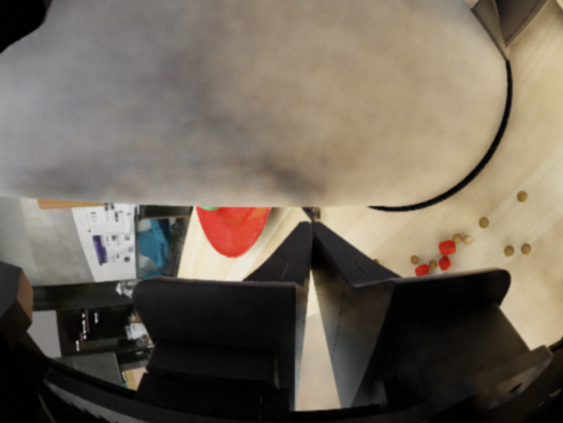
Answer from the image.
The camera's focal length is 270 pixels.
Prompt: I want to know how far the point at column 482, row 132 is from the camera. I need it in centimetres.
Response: ~8.3 cm

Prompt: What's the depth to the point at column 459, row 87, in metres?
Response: ~0.059 m

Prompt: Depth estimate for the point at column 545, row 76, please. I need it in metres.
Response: ~0.066 m

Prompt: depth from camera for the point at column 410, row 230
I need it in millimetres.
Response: ~142 mm

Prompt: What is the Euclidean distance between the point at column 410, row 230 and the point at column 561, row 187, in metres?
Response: ~0.090 m

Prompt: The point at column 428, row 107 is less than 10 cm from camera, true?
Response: Yes

